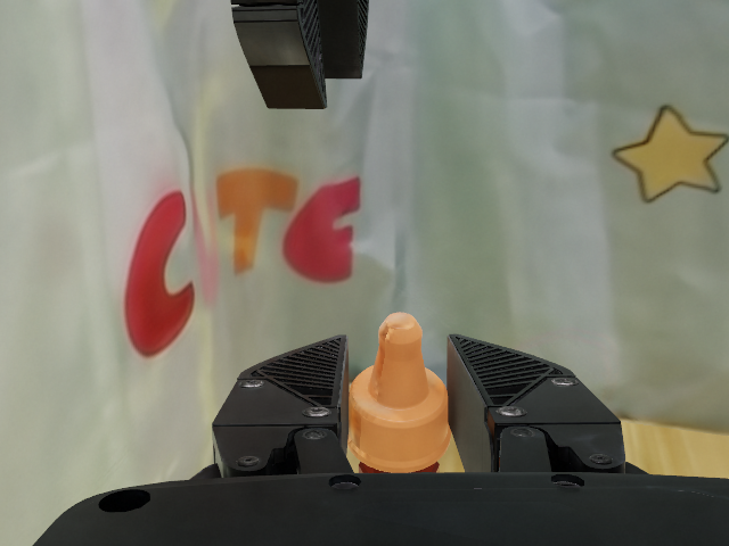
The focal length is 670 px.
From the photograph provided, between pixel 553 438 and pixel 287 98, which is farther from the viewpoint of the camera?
pixel 287 98

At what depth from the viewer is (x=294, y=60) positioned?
26.0cm

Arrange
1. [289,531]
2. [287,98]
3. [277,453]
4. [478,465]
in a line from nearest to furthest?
[289,531] < [277,453] < [478,465] < [287,98]

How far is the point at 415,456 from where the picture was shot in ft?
0.617

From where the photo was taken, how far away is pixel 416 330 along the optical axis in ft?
0.589

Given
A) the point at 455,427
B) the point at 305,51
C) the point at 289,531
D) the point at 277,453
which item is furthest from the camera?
the point at 305,51

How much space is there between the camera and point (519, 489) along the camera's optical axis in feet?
0.231

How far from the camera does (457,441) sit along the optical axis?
0.590 ft

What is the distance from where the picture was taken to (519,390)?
15.2cm

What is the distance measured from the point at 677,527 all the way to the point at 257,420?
0.083 meters

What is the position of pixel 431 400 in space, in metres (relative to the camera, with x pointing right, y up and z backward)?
(0.019, -0.036, -0.189)

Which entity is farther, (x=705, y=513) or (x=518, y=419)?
(x=518, y=419)

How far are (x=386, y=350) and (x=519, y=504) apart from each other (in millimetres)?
114

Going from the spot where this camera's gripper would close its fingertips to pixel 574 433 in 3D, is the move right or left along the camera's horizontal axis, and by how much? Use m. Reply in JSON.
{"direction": "right", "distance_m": 0.028}

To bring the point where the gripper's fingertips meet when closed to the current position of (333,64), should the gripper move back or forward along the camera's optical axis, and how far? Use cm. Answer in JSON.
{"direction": "forward", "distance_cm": 13.6}

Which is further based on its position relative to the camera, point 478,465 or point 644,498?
point 478,465

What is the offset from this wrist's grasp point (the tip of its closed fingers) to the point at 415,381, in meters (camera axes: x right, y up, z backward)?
(0.004, 0.001, 0.016)

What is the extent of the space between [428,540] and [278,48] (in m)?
0.228

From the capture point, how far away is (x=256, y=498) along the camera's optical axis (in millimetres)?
68

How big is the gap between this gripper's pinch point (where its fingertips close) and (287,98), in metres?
0.137

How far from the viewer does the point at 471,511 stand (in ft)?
0.215

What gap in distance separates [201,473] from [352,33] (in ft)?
0.853

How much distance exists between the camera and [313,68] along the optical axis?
26.3 centimetres

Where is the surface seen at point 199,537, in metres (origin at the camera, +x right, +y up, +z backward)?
(-0.015, -0.024, -0.061)

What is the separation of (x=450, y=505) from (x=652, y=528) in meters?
0.019

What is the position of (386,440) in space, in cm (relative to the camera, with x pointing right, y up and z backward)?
(0.6, -4.6, -18.5)
